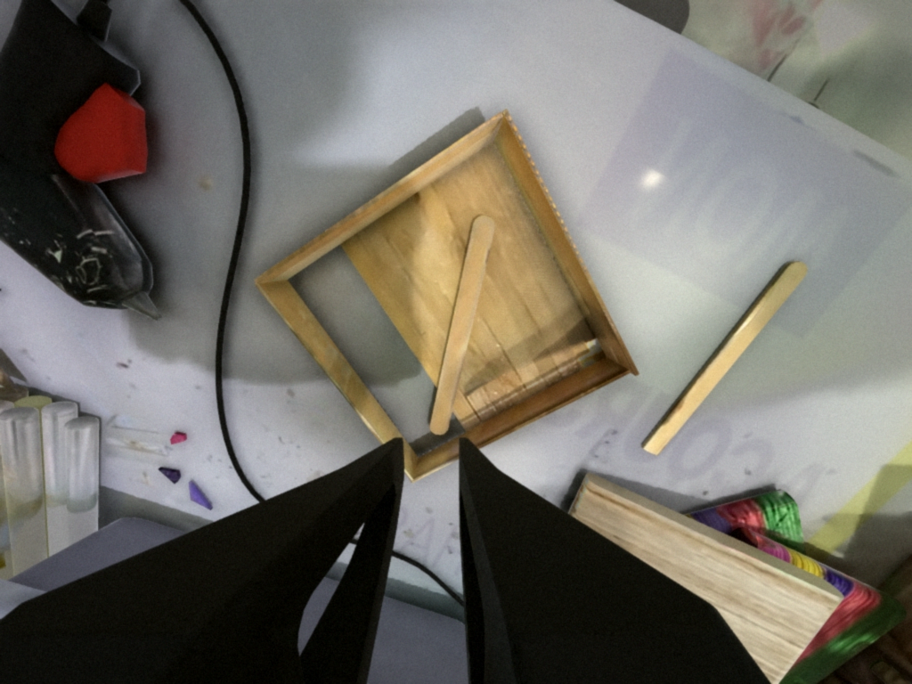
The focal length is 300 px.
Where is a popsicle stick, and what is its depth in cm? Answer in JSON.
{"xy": [689, 405], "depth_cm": 14.3}
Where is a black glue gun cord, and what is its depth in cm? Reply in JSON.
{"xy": [230, 449], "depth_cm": 15.6}
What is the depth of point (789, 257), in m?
0.125
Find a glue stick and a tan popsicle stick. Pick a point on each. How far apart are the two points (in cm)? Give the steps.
Glue stick: pixel (28, 460), depth ~ 14.3 cm
Tan popsicle stick: pixel (447, 394), depth ~ 14.2 cm
Difference across the image ~ 20.1 cm
Depth difference = 14.3 - 14.2 = 0.1 cm
Straight-line distance = sqrt(difference across the image**2 + depth difference**2) = sqrt(20.1**2 + 0.1**2) = 20.1 cm
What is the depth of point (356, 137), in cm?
11.6
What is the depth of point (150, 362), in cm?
14.6
